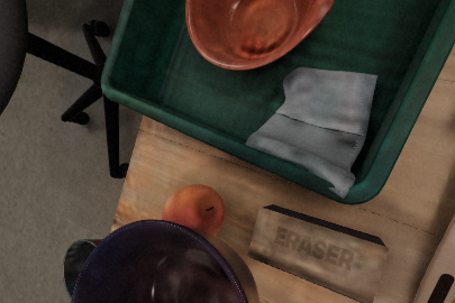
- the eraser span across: 6.4 cm
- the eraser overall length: 12.8 cm
